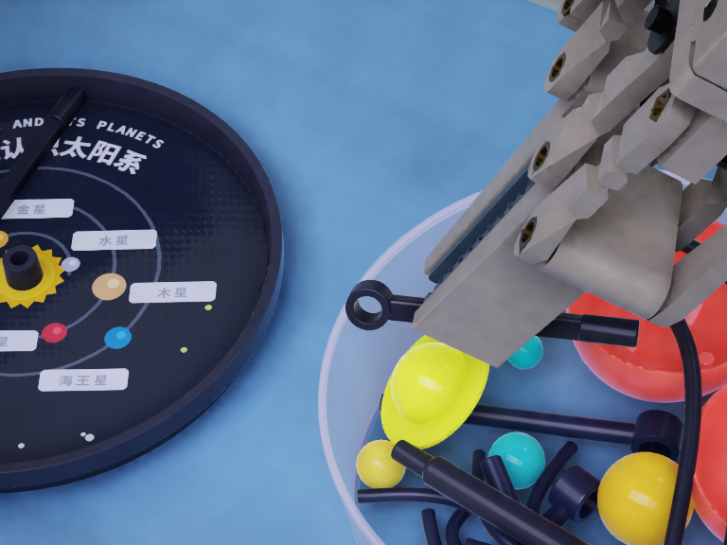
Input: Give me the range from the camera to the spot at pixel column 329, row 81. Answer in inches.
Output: 22.8
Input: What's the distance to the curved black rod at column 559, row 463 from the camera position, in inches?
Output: 19.1
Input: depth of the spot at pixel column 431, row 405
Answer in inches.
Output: 18.9
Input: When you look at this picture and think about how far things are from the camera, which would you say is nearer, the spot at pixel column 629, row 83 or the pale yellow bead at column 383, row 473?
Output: spot at pixel column 629, row 83
